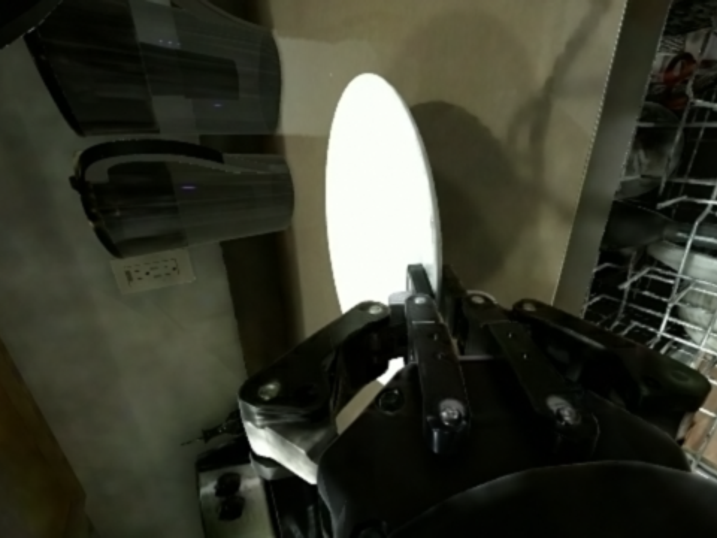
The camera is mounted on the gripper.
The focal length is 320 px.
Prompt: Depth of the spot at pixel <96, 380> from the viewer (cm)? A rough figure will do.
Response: Measured from the camera, the spot at pixel <96, 380> is 68 centimetres away.

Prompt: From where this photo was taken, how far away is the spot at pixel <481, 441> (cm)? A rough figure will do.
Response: From the lens, the spot at pixel <481, 441> is about 7 centimetres away.

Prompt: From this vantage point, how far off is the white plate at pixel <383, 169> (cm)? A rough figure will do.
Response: From the lens, the white plate at pixel <383, 169> is about 20 centimetres away.

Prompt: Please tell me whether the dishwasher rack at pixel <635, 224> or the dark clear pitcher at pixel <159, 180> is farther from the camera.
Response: Checking the dishwasher rack at pixel <635, 224> against the dark clear pitcher at pixel <159, 180>, the farther from the camera turns out to be the dark clear pitcher.

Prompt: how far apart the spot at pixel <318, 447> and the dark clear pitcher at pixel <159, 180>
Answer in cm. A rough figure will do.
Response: As the crow flies, the spot at pixel <318, 447> to the dark clear pitcher at pixel <159, 180> is 48 centimetres.

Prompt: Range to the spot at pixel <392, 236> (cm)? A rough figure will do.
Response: Relative to the camera, the spot at pixel <392, 236> sits at a depth of 20 centimetres.

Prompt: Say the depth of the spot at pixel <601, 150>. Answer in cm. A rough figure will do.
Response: Along the camera's viewing axis, the spot at pixel <601, 150> is 14 centimetres out.

